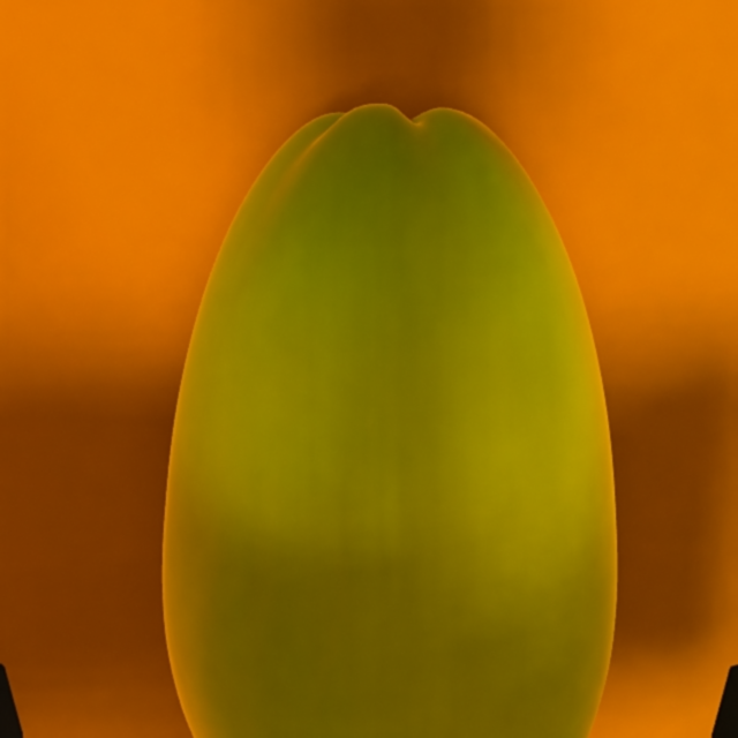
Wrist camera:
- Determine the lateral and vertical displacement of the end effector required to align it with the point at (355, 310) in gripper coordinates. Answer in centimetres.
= left by 0.1, up by 4.8
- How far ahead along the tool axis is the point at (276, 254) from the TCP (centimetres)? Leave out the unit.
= 1.5
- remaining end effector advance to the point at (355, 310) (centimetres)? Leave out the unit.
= 0.7
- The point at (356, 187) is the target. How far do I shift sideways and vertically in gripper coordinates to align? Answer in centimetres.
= left by 0.1, up by 5.9
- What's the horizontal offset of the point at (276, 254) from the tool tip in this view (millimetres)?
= left by 10
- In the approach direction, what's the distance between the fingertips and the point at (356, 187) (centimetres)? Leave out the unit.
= 1.6
